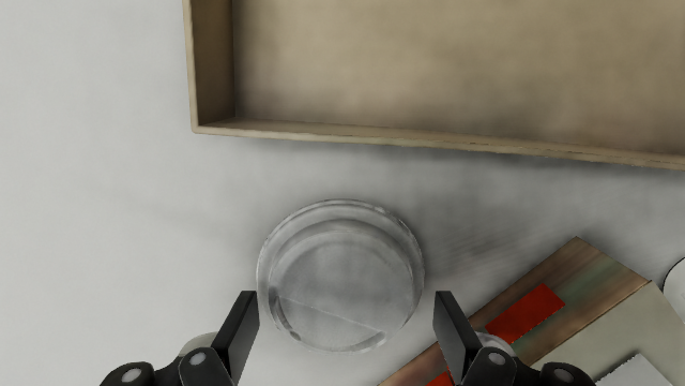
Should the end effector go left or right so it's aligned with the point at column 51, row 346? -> left
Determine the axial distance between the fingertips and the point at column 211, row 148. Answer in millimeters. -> approximately 8 mm
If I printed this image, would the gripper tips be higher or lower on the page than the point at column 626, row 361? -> higher
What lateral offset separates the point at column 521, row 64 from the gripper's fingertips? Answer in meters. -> 0.078 m right
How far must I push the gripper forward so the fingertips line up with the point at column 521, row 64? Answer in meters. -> approximately 0.006 m
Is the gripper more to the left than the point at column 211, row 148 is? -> no
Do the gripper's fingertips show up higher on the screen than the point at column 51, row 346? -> yes
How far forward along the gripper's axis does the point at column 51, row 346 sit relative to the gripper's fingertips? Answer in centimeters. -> approximately 0.9 cm
